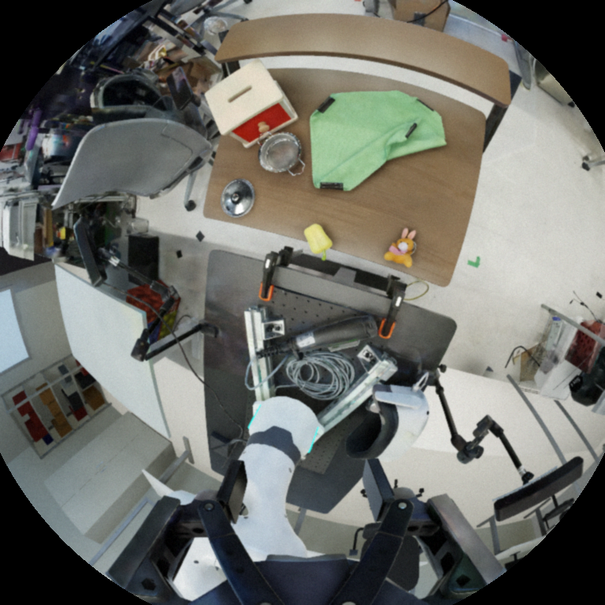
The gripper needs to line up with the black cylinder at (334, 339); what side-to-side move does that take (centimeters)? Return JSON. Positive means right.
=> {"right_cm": 6.0}
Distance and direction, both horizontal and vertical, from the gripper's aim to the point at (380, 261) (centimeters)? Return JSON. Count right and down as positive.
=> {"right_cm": 16.5, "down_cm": -17.8}
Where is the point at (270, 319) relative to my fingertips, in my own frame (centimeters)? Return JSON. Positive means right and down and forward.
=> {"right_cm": -7.1, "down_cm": -5.4, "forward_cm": 38.0}
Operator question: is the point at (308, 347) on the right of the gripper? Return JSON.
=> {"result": true}
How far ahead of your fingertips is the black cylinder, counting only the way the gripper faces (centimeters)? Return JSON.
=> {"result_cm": 31.9}
